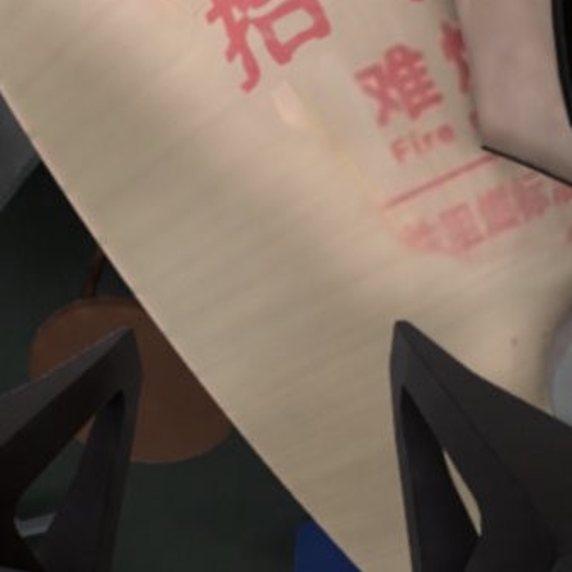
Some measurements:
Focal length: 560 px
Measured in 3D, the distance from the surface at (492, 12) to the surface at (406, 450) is 0.187 m.
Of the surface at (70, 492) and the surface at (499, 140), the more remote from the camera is the surface at (499, 140).
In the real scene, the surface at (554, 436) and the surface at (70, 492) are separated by 0.090 m, point to point.
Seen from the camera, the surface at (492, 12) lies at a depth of 0.203 m.
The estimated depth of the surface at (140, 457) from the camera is 0.876 m.
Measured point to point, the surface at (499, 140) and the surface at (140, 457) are 0.792 m apart.
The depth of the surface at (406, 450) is 0.106 m.
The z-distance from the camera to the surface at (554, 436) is 0.063 m.
